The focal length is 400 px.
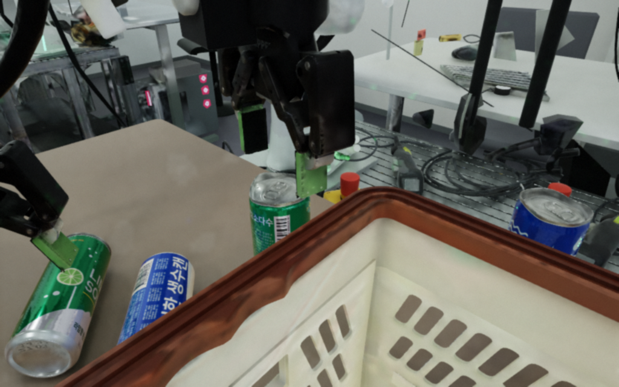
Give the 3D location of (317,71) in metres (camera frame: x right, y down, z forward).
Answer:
(0.004, -0.067, 0.216)

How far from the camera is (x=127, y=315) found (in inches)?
12.91

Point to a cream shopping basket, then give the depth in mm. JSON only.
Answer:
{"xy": [392, 227], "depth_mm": 181}

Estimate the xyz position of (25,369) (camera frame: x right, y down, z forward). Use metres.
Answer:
(-0.229, 0.142, 0.319)

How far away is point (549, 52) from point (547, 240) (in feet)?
1.404

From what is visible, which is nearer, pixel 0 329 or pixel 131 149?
pixel 0 329

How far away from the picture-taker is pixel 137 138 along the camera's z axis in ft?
2.425

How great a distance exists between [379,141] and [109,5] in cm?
91.3

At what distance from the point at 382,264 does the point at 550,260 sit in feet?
0.245

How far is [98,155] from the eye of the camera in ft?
2.222

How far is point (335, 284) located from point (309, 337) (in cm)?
21.2

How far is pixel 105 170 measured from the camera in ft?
2.077

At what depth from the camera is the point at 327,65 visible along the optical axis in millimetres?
218

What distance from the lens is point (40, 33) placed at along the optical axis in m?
0.303

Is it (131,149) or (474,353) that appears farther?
(131,149)

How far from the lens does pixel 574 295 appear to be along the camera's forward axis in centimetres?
13.4

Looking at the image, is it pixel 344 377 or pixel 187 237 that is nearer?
pixel 344 377

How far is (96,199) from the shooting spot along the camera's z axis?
1.834ft
